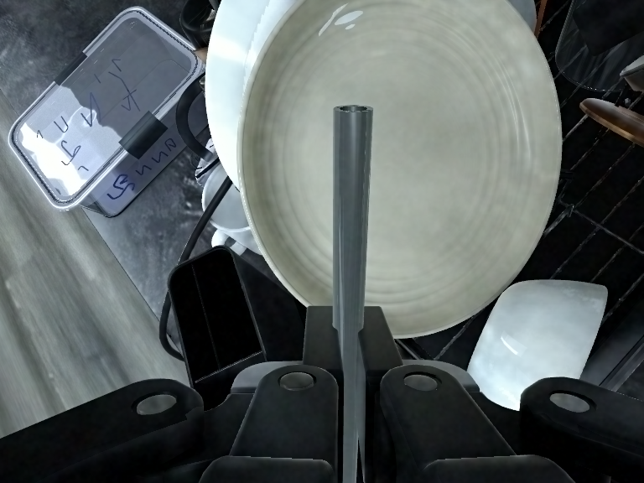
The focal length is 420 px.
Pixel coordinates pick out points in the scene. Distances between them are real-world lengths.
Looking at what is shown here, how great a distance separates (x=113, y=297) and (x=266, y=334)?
4.933 ft

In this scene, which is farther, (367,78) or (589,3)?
(589,3)

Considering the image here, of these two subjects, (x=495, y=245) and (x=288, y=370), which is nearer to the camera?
(x=288, y=370)

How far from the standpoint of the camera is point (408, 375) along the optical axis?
0.06 meters

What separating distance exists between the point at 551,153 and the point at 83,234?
1.87 metres

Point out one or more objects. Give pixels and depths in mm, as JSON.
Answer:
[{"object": "copper lid", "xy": [614, 116], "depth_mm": 296}, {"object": "lidded container", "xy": [127, 106], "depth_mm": 540}, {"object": "black curved band", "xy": [192, 92], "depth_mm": 396}]

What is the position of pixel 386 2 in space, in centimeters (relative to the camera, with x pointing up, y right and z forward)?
(14.4, 3.9, 25.4)

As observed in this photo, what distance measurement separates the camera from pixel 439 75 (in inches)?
11.10

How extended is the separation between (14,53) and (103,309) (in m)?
1.04

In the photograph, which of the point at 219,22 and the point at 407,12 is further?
the point at 407,12

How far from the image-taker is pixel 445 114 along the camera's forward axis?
0.29 m

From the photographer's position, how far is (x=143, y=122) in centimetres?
52.0

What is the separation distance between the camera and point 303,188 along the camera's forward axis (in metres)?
0.26

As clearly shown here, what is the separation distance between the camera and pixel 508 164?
31.0cm

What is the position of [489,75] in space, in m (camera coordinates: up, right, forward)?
(0.115, 0.116, 0.292)

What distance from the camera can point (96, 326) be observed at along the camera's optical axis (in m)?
1.58

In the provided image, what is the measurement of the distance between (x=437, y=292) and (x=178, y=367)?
1.33 meters

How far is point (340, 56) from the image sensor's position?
25.6 cm
